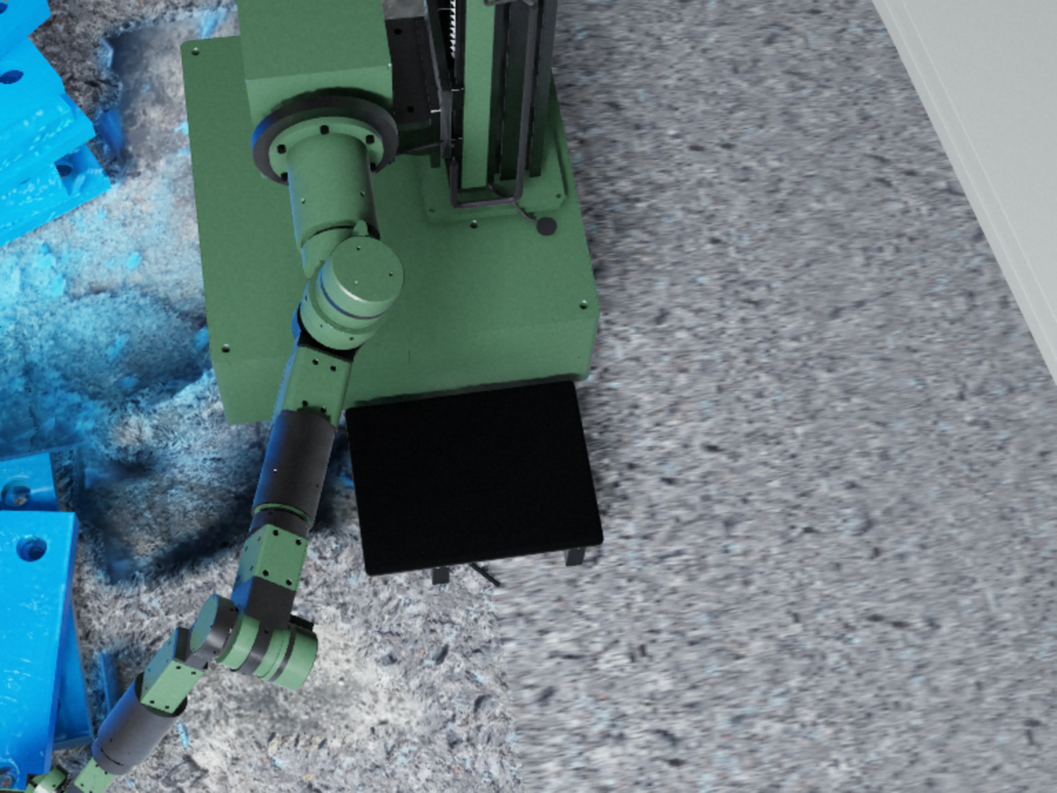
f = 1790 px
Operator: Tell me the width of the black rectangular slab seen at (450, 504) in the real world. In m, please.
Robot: Just about 0.31 m.
